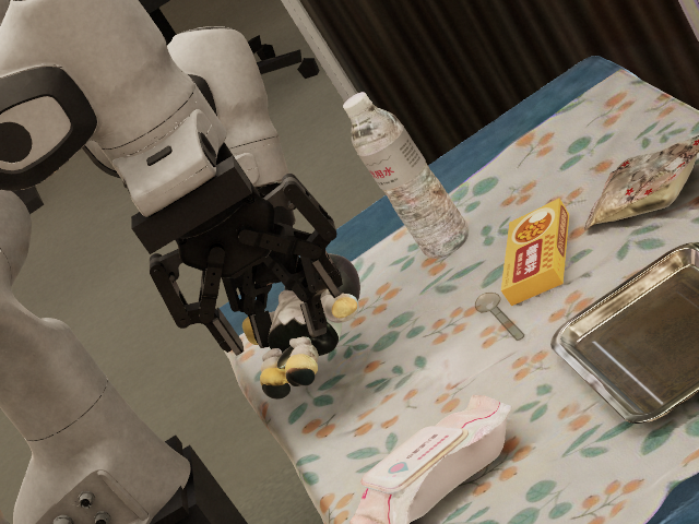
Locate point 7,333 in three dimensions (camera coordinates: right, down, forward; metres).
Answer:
(-0.351, 0.073, 2.053)

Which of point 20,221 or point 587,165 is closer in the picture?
point 20,221

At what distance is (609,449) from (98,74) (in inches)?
23.84

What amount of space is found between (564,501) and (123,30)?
0.598 meters

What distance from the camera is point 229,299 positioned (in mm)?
2169

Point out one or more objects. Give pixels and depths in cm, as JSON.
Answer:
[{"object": "spoon", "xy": [484, 301], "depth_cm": 216.6}, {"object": "yellow snack package", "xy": [542, 262], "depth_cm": 211.9}, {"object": "snack bag", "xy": [623, 193], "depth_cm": 212.7}, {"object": "clear water bottle", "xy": [426, 207], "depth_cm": 228.5}]

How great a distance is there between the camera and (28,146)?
148.1cm

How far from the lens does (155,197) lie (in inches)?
57.96

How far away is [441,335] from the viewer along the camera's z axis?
85.03 inches

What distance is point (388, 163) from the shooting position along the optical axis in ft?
7.417

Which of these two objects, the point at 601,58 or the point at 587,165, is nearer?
the point at 587,165

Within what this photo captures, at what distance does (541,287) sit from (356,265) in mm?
380

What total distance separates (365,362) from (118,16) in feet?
2.649

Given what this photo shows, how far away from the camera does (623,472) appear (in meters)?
1.755

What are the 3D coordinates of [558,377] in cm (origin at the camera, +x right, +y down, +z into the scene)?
(20.4, 11.2, 195.1)

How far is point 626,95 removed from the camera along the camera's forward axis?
2410 millimetres

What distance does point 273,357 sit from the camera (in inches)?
83.69

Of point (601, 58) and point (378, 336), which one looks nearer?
point (378, 336)
